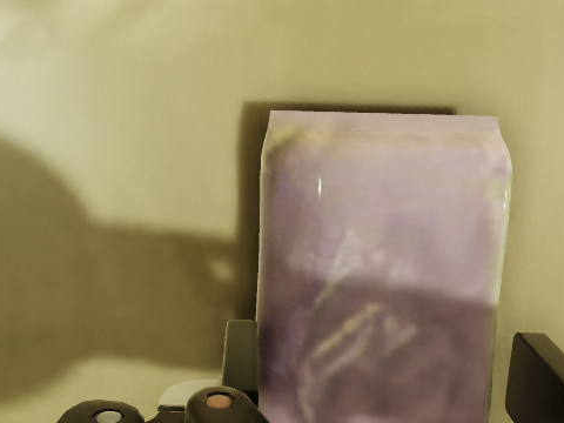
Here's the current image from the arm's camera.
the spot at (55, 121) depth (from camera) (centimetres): 15.9
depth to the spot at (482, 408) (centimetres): 15.6
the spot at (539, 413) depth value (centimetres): 14.6
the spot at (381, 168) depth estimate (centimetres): 14.4
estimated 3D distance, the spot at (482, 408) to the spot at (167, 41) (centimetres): 11.3
